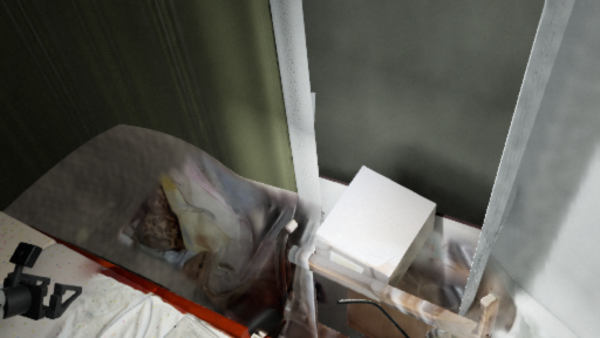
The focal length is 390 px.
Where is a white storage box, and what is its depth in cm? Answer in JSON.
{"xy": [379, 245], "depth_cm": 73.5}
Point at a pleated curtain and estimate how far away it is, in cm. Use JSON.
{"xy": [288, 39], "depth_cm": 62.0}
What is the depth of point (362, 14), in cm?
119.3
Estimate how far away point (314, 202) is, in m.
0.84
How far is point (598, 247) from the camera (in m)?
0.45
